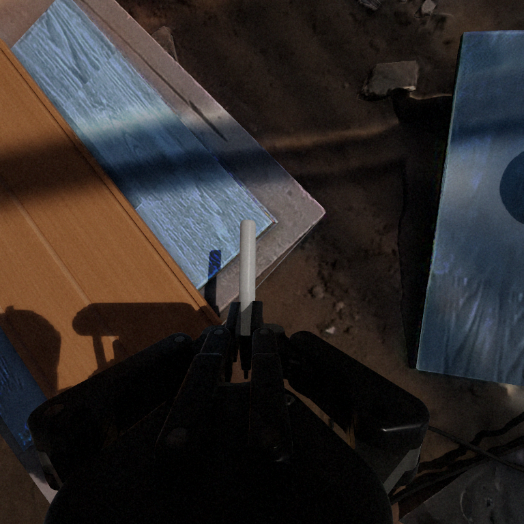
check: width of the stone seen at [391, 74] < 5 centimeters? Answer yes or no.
no
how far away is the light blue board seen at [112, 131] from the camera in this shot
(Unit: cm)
27.2
